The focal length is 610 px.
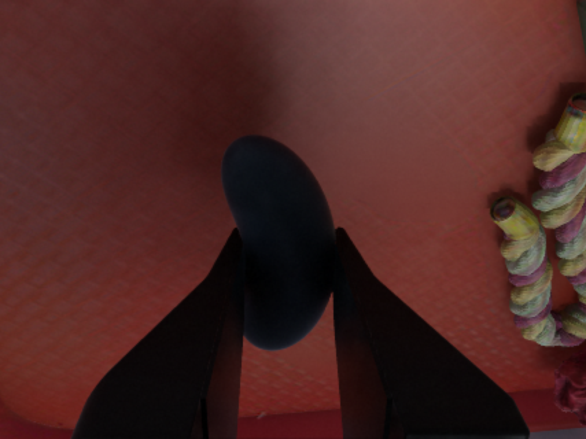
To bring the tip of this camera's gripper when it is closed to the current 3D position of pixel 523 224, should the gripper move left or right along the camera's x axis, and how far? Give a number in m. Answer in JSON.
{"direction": "right", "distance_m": 0.085}

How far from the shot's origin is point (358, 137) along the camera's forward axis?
0.207 metres

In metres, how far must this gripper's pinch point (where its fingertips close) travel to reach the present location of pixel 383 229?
0.076

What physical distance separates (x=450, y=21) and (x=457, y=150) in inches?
1.96

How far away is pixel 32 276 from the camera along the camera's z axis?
9.15 inches

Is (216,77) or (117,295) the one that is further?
(117,295)

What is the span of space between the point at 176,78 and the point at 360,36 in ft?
0.185

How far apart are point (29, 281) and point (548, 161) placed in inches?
7.64

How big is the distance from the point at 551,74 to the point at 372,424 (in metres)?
0.137

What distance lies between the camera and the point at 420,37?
0.605 feet

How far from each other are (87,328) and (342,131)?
139mm

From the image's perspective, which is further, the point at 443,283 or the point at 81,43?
the point at 443,283

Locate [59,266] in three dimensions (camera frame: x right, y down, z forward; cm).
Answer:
(-8.9, 1.8, 23.1)

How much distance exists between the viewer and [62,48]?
17.2cm

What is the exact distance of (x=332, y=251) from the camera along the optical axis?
160 mm

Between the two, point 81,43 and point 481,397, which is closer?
point 481,397

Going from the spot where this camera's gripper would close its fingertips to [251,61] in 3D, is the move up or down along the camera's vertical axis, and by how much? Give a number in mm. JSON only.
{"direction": "up", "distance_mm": 55}

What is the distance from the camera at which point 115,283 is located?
0.790 ft

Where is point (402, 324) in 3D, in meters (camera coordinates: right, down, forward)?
(0.022, 0.021, 0.126)

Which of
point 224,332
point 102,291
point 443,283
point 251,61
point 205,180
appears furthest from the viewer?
point 443,283

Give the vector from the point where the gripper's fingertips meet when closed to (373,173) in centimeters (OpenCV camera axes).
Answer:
(2.9, -2.4, 4.7)

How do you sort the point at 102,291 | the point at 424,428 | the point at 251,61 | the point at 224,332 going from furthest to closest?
the point at 102,291, the point at 251,61, the point at 224,332, the point at 424,428

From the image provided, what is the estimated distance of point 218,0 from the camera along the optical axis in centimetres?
16.9

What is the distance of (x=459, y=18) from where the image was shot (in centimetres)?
18.2

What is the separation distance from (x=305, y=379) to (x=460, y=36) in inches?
7.31

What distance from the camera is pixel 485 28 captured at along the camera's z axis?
0.185 meters

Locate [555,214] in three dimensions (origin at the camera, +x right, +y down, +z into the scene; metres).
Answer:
(0.095, -0.002, 0.224)
